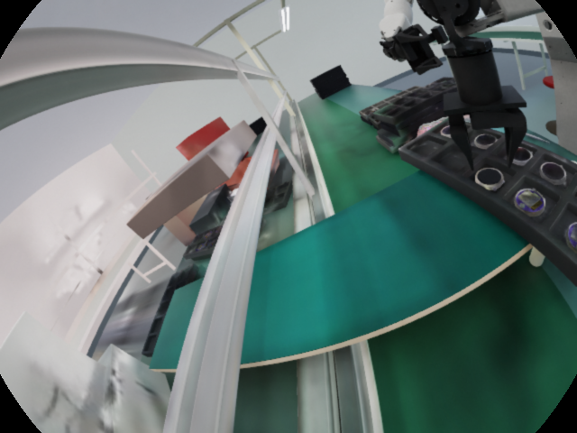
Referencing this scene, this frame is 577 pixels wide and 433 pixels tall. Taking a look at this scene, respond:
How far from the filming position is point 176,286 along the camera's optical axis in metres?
0.748

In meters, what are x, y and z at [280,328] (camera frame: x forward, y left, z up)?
(0.279, 0.010, -0.151)

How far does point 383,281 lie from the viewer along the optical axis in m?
0.248

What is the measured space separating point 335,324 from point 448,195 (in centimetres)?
24.3

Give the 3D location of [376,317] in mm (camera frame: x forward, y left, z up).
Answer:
(220, -97, -111)

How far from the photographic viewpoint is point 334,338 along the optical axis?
0.228m

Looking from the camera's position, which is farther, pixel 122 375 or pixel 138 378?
pixel 138 378

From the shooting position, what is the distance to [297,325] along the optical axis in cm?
27.0

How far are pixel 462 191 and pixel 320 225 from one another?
248mm

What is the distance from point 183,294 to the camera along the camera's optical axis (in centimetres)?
49.2

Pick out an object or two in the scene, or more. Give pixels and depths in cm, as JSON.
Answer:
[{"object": "small round disc", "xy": [489, 181], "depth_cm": 21.7}, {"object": "green stand", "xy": [319, 286], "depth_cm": 30.1}]

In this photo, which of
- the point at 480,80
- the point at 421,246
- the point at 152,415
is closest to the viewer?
the point at 480,80

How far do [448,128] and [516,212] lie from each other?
0.872ft

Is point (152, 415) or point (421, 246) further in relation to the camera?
point (152, 415)

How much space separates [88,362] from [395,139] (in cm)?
104.2

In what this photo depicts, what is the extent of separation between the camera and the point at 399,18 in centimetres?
42.2

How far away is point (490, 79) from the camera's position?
0.133 meters

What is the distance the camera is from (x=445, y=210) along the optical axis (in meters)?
0.262
